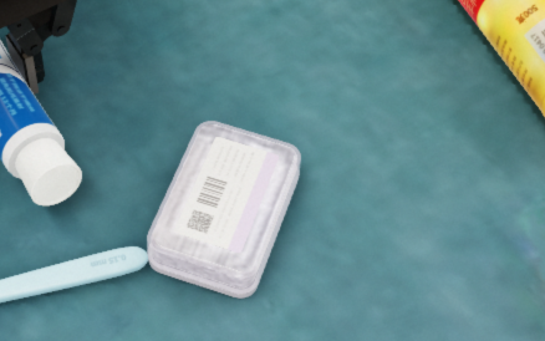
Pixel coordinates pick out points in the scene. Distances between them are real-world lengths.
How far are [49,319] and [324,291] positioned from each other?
0.498 ft

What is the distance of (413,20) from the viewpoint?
729 mm

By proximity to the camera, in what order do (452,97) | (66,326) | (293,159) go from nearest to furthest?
(66,326)
(293,159)
(452,97)

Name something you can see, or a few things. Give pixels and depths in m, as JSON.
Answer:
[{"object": "toothbrush", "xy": [26, 289], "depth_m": 0.593}, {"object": "purple soap box", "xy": [197, 215], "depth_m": 0.604}]

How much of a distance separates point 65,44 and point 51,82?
0.032m

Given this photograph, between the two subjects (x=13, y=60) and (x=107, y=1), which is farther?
(x=107, y=1)

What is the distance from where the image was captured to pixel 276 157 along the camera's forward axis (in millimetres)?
629

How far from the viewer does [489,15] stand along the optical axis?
0.685 meters

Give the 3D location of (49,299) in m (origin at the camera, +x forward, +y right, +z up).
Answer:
(0.598, -0.122, -0.071)

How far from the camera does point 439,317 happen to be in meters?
0.607

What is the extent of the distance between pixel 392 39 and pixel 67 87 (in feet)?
0.696

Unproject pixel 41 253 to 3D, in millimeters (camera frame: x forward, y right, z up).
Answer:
(614, -130, -47)

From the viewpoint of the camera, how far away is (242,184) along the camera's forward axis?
617 millimetres

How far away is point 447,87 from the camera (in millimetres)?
699

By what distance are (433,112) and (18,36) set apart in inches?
10.16

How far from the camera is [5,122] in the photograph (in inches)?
23.75

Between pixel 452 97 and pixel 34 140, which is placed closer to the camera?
pixel 34 140

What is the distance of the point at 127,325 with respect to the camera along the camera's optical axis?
23.33 inches
